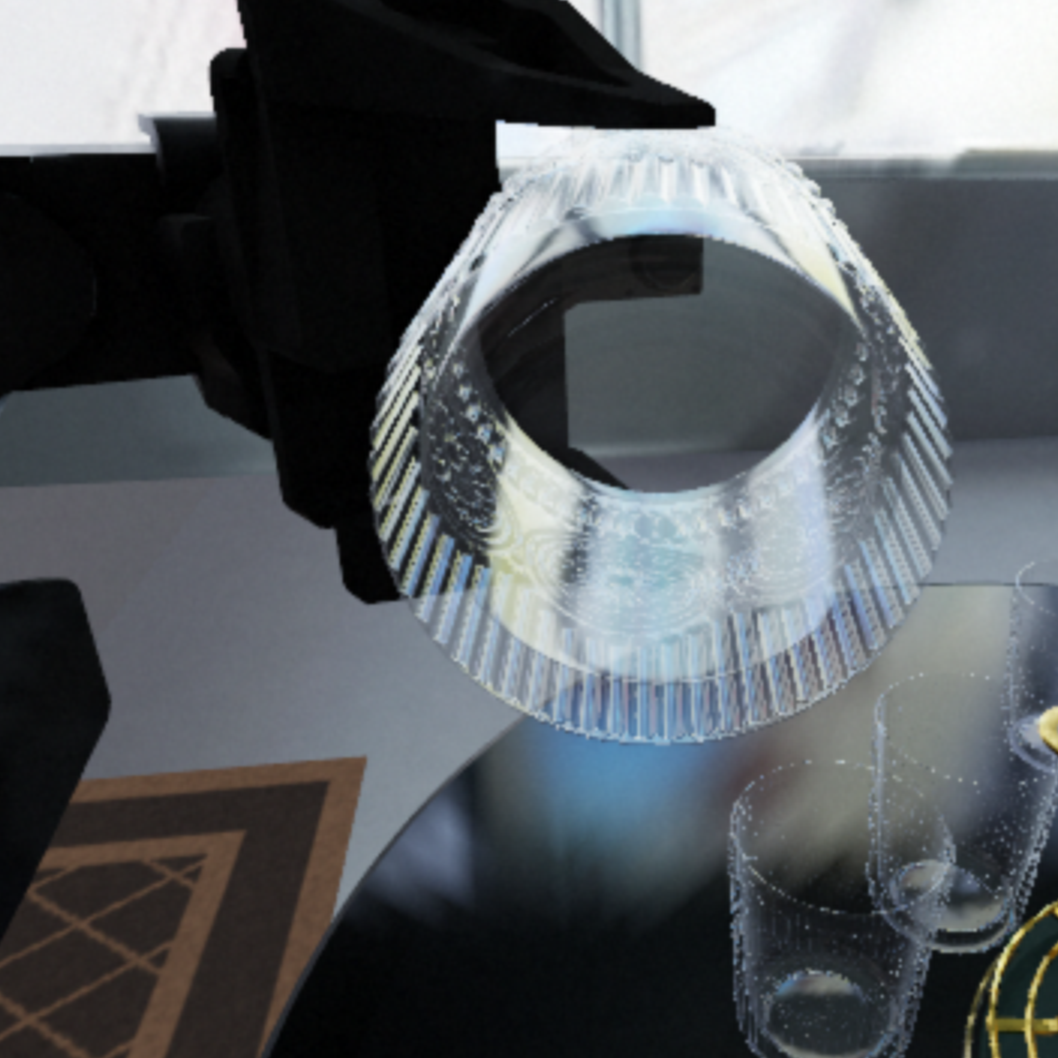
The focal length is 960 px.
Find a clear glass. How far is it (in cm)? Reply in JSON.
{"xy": [668, 401], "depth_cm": 10.4}
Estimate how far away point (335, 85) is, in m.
0.165
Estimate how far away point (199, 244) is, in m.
0.223
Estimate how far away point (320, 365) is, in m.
0.197
